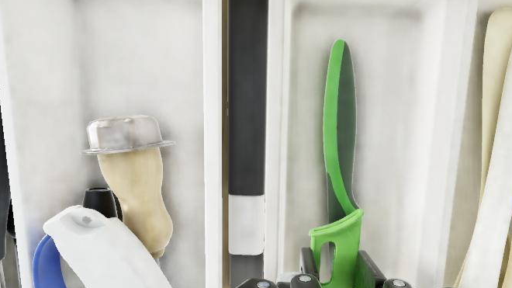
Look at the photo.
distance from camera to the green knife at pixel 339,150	7 in
